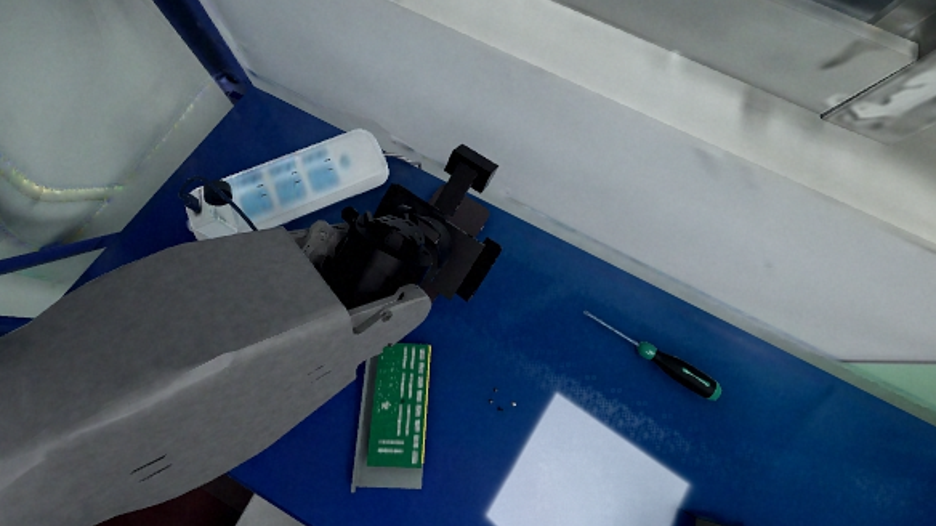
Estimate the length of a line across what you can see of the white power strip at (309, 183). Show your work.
Actual size: about 8.0 cm
Edges: (297, 150), (319, 209)
Size in the image = sqrt((319 - 297)^2 + (209 - 150)^2) = 63 px
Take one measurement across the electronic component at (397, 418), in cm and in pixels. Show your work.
Actual size: about 7.0 cm
Edges: (359, 416), (426, 420)
Size in the image = sqrt((426 - 359)^2 + (420 - 416)^2) = 67 px
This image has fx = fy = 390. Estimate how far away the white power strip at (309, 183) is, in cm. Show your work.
Depth = focal length * actual size / size in the image = 390 * 8.0 / 63 = 49.5 cm
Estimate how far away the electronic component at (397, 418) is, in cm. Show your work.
Depth = focal length * actual size / size in the image = 390 * 7.0 / 67 = 40.7 cm
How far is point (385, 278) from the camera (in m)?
0.244
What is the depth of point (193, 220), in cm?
40.2
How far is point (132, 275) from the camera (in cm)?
19.3
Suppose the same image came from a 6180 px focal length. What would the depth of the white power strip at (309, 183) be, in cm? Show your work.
Depth = focal length * actual size / size in the image = 6180 * 8.0 / 63 = 784.8 cm
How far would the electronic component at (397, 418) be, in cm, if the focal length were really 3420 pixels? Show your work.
Depth = focal length * actual size / size in the image = 3420 * 7.0 / 67 = 357.3 cm
